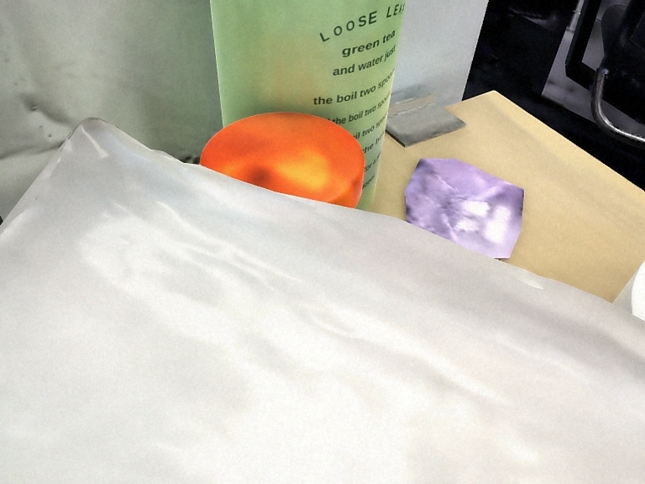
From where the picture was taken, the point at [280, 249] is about 13.4 centimeters away.
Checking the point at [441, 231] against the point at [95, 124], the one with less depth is the point at [95, 124].
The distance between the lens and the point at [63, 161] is 13.1 centimeters.
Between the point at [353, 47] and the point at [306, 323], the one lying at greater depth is the point at [353, 47].
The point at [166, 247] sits 12.3 centimeters from the camera.
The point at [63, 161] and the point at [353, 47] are 13.4 centimeters apart.
